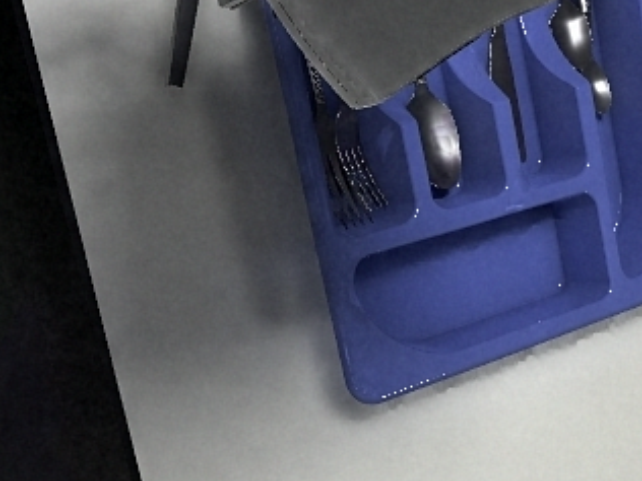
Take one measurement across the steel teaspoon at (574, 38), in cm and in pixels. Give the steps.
True span ≈ 4.4 cm
Endpoints: (558, 6), (587, 62)
Span in the image = √((587 − 558)² + (62 − 6)²) = 63 px
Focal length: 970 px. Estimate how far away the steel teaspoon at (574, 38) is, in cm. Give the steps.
Distance from the camera = focal length × true span ÷ span in the image = 970 × 4.4 ÷ 63 = 67.7 cm
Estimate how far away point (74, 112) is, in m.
0.519
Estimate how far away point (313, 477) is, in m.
0.605
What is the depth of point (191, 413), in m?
0.563
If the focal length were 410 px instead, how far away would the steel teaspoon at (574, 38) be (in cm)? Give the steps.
Distance from the camera = focal length × true span ÷ span in the image = 410 × 4.4 ÷ 63 = 28.6 cm
